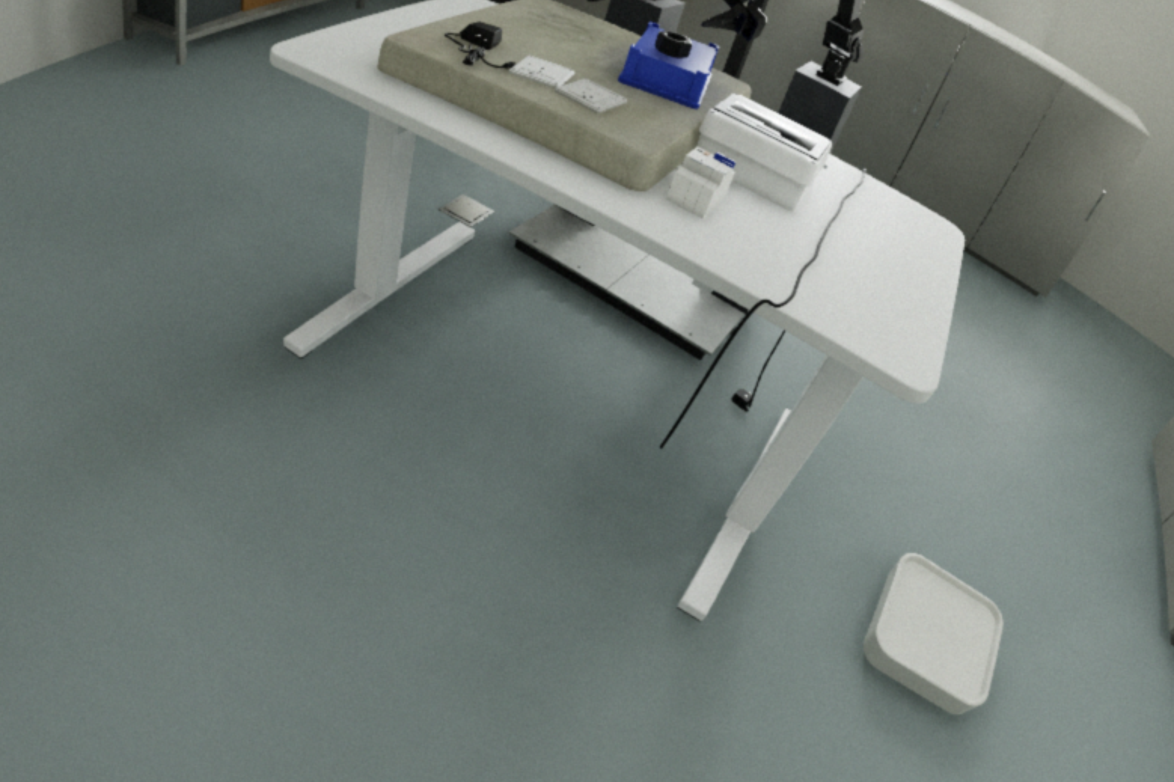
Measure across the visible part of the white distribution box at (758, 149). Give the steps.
Real size ≈ 19.6 cm
Opposite edges: (703, 122), (815, 178)
Size in pixels = √((815 - 703)² + (178 - 122)²) = 125 px
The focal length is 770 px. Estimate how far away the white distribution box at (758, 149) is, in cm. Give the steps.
Distance from the camera = focal length × real size / size in pixels = 770 × 19.6 / 125 = 120.7 cm
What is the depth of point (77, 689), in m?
0.99
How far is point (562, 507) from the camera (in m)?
1.50
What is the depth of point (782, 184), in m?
1.14
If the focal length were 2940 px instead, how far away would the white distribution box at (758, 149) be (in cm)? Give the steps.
Distance from the camera = focal length × real size / size in pixels = 2940 × 19.6 / 125 = 461.0 cm
